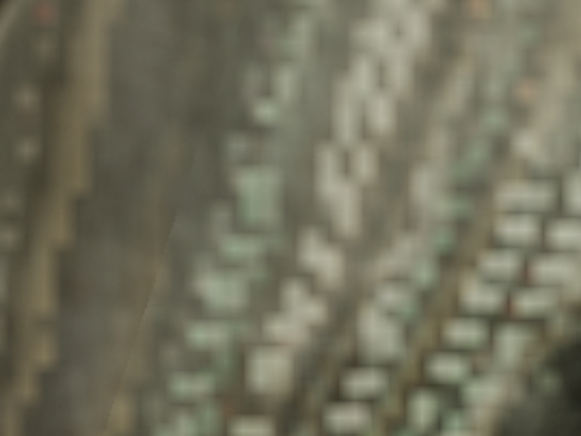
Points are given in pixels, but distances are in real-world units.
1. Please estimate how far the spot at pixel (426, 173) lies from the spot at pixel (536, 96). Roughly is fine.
1 cm
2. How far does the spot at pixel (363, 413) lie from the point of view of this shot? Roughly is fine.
7 cm
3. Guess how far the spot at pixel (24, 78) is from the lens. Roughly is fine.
8 cm
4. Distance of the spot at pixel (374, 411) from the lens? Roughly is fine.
7 cm
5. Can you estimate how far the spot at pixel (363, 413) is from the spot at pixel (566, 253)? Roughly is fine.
2 cm
